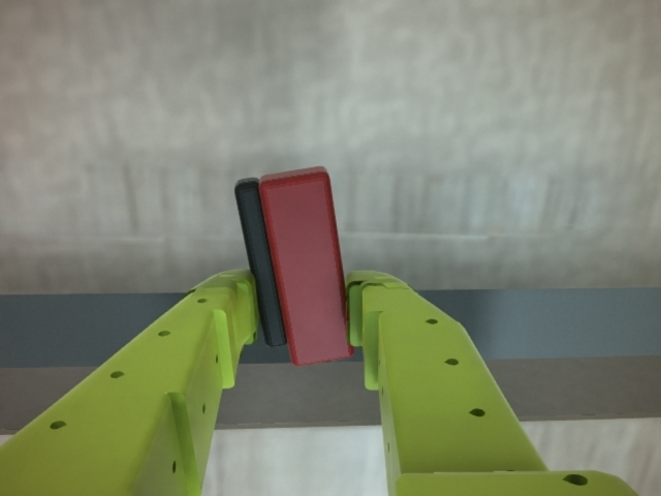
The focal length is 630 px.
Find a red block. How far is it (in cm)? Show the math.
Pixel: (309, 266)
Edge pixels: (254, 275), (341, 260)
Size in pixels = sqrt((341 - 254)**2 + (275 - 260)**2) = 88 px
Physical size ~ 1.5 cm
Distance = focal length * physical size / size in pixels = 630 * 1.5 / 88 = 10.7 cm
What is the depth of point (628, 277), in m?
0.171
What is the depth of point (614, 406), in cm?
13.6
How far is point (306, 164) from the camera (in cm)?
15.3
